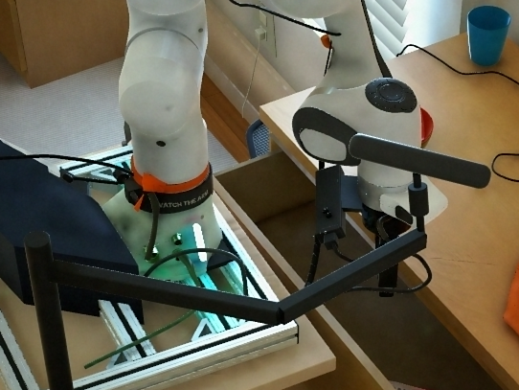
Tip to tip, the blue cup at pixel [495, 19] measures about 0.1 metres.
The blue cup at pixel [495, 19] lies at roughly 2.7 metres from the camera.
